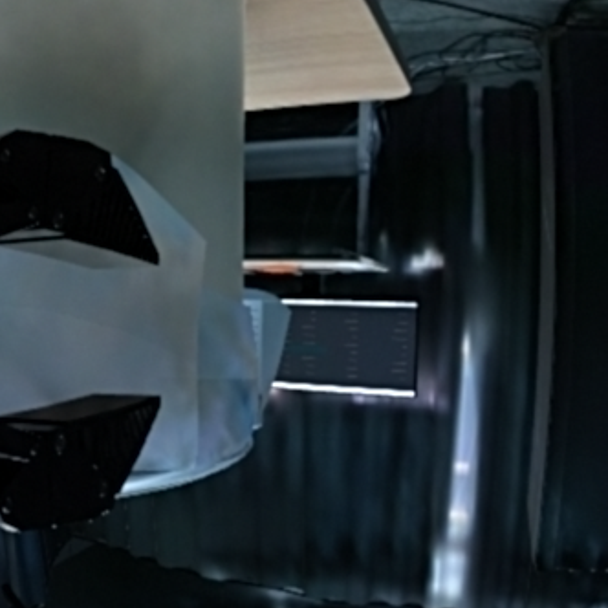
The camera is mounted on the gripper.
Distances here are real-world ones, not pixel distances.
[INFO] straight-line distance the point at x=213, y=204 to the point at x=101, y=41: 9 cm
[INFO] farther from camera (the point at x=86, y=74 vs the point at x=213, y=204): The point at x=213, y=204
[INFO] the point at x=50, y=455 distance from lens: 13 cm
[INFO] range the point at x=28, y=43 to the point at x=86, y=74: 3 cm
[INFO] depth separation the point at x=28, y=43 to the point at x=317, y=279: 194 cm
